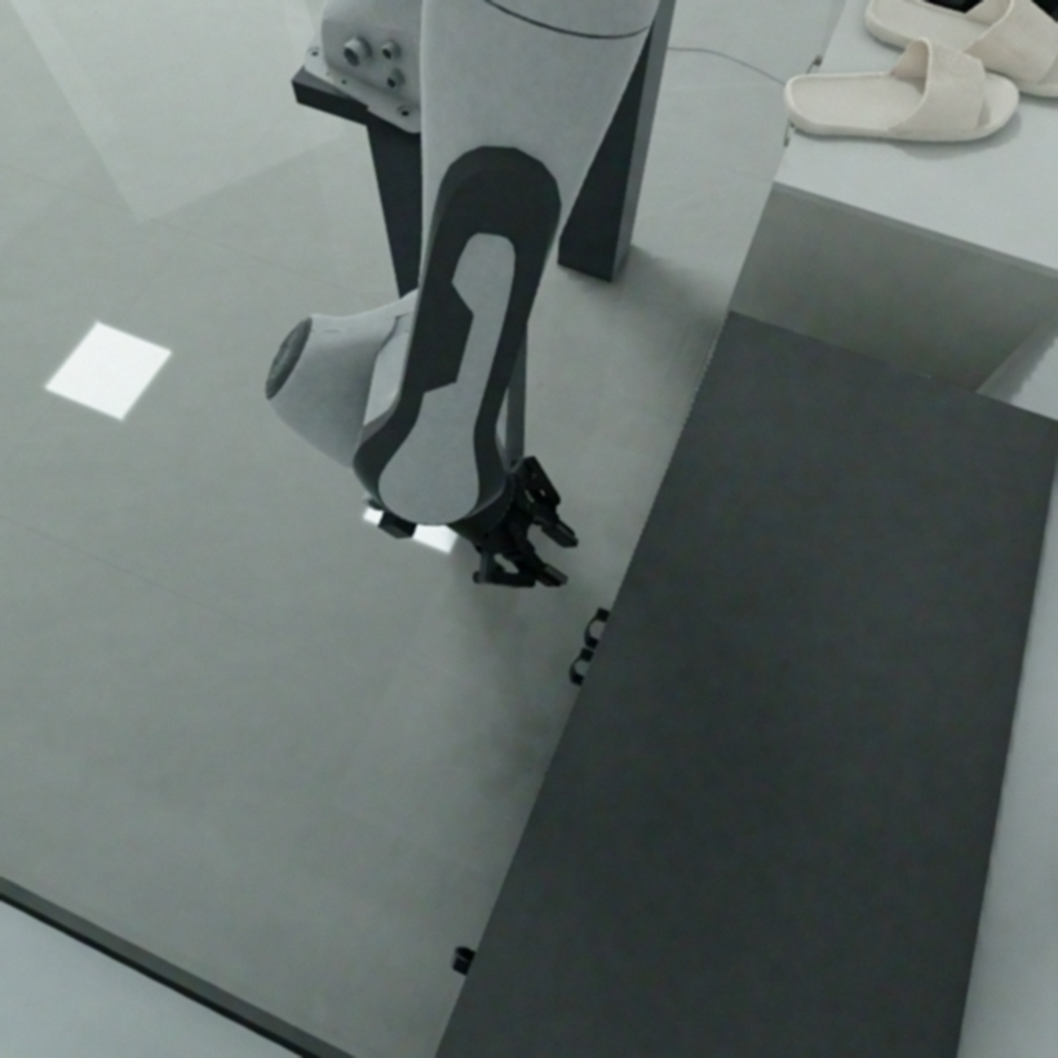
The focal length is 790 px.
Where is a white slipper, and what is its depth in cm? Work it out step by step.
Position in the image: (970, 109)
Opposite edges: (785, 88), (1016, 88)
Size in the image = 1016 - 785 = 231 px
True size ≈ 25.3 cm
Distance = focal length * true size / size in the image = 790 * 25.3 / 231 = 86.5 cm
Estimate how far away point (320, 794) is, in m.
1.41
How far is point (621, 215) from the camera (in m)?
1.70
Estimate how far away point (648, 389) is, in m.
1.77
